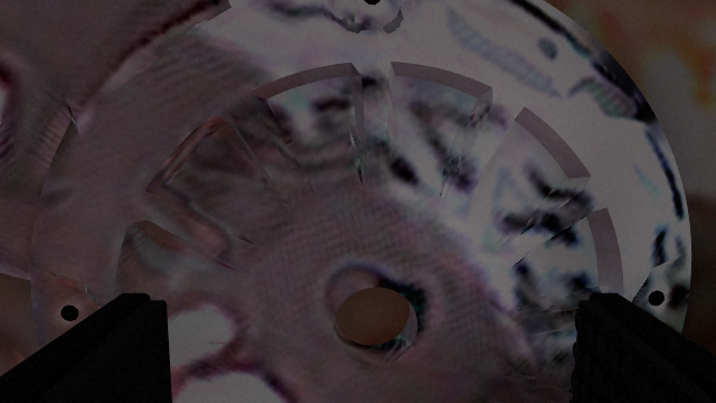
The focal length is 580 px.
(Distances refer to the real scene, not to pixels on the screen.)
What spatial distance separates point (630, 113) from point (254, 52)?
7.4 centimetres

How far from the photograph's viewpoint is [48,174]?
0.113 m

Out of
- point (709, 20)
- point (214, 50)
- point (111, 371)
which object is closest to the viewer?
point (111, 371)

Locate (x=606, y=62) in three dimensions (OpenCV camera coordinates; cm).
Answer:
(4.9, -2.7, 11.4)

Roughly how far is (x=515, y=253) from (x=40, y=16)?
0.321 ft

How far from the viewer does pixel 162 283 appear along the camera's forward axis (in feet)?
0.381

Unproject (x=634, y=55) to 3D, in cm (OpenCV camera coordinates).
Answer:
(6.1, -3.2, 12.7)

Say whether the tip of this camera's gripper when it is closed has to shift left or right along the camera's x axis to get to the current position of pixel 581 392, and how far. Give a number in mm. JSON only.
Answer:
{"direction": "right", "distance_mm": 32}

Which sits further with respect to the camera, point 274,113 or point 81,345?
point 274,113

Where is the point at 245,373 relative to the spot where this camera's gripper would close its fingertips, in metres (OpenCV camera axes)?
(-0.024, 0.010, 0.014)

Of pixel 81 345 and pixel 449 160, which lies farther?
pixel 449 160

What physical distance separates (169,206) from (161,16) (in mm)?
35

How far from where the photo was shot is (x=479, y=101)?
111 millimetres

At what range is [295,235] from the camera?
10.8cm

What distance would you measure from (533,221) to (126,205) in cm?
7.7

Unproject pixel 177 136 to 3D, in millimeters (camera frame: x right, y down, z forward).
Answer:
(-33, -12, 105)

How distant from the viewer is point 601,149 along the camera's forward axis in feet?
0.365

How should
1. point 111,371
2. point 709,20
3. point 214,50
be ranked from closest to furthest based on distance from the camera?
point 111,371, point 214,50, point 709,20

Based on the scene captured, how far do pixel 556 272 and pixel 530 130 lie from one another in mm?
30

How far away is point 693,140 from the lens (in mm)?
130

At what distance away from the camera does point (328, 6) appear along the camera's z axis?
0.107 meters

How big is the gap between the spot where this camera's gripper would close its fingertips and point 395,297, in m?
0.037

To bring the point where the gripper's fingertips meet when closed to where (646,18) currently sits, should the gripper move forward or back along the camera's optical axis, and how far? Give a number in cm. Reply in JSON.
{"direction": "forward", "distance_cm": 2.6}

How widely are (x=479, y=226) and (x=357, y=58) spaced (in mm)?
39

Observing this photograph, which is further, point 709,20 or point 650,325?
point 709,20

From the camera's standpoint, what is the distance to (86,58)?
0.349ft

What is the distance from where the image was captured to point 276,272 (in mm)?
110
